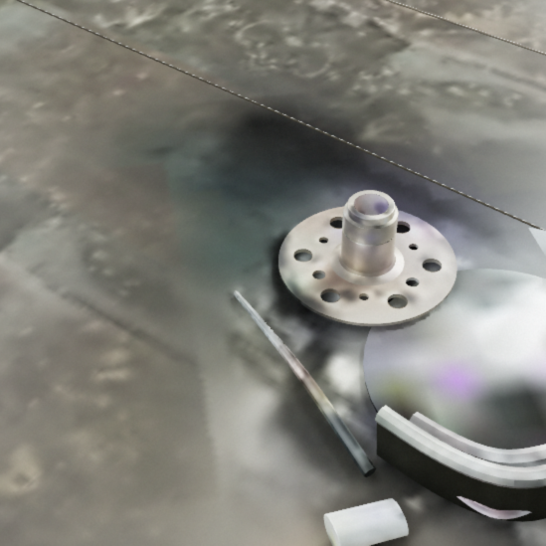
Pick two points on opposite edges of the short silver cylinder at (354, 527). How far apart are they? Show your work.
Physical span ≈ 3.5 cm
Edge pixels: (327, 534), (403, 515)
Apparent span = √((403 - 327)² + (534 - 515)²) = 78 px
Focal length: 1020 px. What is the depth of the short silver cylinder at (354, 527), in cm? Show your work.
Distance from the camera = focal length · physical span / apparent span = 1020 · 3.5 / 78 = 45.8 cm
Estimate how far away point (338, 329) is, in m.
0.550
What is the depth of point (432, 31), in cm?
77.5
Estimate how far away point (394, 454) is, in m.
0.477
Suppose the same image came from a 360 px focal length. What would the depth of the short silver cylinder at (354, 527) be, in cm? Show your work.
Distance from the camera = focal length · physical span / apparent span = 360 · 3.5 / 78 = 16.2 cm
